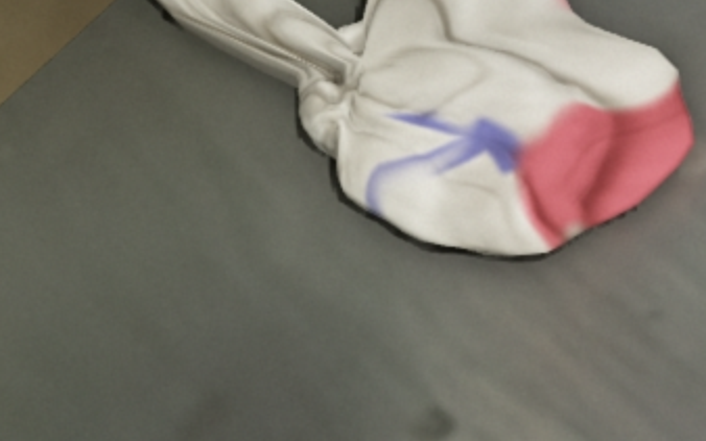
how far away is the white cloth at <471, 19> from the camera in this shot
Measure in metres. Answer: 1.52 m.
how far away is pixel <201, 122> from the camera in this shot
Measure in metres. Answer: 1.54 m.
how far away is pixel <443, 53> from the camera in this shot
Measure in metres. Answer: 1.51 m.
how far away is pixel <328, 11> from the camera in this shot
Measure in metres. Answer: 1.56 m.
